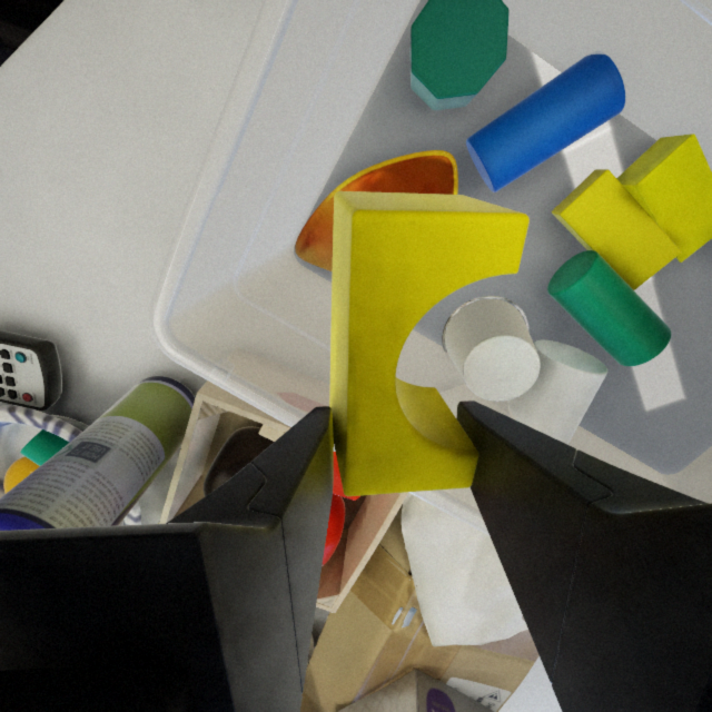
Find the distance between the green toy block at pixel 439,72 and the flat yellow block at pixel 634,251.
Answer:
About 0.132 metres.
Could you check which is nearer to the camera, the spot at pixel 38,443 or the blue cylinder at pixel 584,91?
Answer:
The blue cylinder at pixel 584,91.
Given the spot at pixel 147,358 and the white cylinder at pixel 496,336, return the one farther from the camera.
Answer:
The spot at pixel 147,358.
Hey, which is nearer the camera, the green toy cylinder at pixel 595,283 or the green toy block at pixel 439,72?
Answer:
The green toy block.
Find the distance between the flat yellow block at pixel 634,251 and the camera.
Answer:
About 0.216 metres.
For the spot at pixel 152,505 and the spot at pixel 209,658, how much farther from the camera is the first?
Answer:
About 0.312 metres.
is the spot at pixel 40,332 nearer to camera compared to the spot at pixel 199,395
True or false?
Answer:
False.
